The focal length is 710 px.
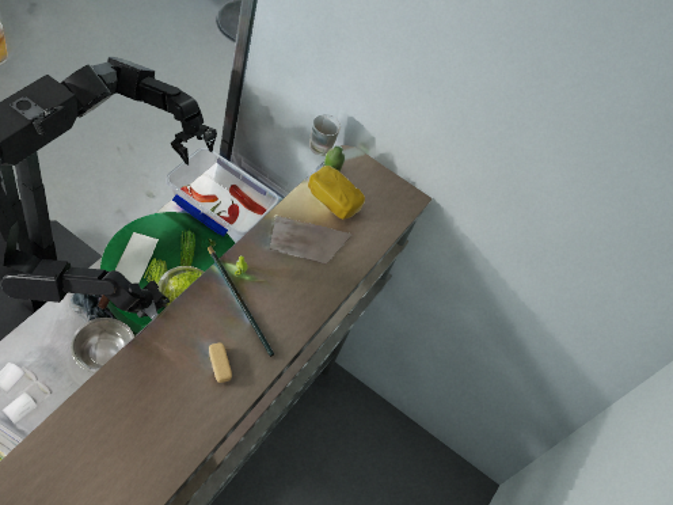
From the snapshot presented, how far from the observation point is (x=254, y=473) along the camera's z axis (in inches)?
112.65

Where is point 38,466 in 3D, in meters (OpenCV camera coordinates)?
(-0.650, 0.466, 1.523)

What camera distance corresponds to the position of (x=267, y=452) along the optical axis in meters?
2.92

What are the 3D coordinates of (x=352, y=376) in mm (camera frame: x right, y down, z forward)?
(70, 561, 3211)

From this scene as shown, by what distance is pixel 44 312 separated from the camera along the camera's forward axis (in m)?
2.20

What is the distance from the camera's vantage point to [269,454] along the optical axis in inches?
114.97

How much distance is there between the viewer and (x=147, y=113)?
12.557 feet

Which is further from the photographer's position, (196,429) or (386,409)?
(386,409)

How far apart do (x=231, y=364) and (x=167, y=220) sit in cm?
83.0

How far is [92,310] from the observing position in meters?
2.21

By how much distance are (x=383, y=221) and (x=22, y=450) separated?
45.48 inches

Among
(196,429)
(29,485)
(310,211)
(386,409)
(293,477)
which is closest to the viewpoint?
(29,485)

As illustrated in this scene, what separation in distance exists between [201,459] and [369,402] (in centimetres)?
162.2

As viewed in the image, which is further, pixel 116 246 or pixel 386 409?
pixel 386 409

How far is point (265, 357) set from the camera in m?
1.80

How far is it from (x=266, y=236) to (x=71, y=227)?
1.68 metres

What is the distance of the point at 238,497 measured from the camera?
279.1 centimetres
